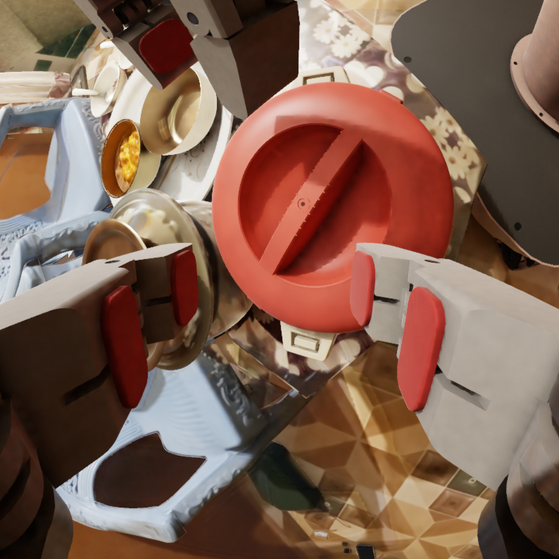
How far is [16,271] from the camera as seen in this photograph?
1.334ft

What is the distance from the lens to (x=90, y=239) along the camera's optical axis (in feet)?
0.84

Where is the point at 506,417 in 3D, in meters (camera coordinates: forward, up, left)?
(0.040, -0.025, -0.043)

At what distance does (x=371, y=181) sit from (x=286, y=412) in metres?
0.54

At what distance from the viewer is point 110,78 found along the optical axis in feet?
1.41

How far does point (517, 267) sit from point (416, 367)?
0.56 metres

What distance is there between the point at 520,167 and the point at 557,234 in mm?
111

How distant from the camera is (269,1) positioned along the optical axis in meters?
0.08

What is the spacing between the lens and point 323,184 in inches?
7.05

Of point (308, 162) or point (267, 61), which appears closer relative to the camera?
point (267, 61)

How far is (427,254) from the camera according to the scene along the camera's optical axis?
164 mm

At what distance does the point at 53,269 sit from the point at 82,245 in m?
0.11

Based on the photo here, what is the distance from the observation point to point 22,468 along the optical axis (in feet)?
0.09

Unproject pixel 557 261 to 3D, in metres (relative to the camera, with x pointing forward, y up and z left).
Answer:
(0.297, 0.040, -0.406)

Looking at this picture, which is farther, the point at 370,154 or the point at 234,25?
the point at 370,154

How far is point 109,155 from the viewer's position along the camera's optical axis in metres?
0.41

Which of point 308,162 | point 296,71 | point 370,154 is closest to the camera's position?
point 296,71

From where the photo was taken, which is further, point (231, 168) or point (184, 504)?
point (184, 504)

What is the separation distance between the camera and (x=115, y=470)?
71.1cm

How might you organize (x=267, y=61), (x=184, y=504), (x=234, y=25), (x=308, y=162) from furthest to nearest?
(x=184, y=504), (x=308, y=162), (x=267, y=61), (x=234, y=25)

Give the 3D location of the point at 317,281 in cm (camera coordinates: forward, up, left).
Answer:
(20.6, -0.2, -2.6)

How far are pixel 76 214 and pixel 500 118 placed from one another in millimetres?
912

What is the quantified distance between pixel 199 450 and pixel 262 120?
1.886 feet
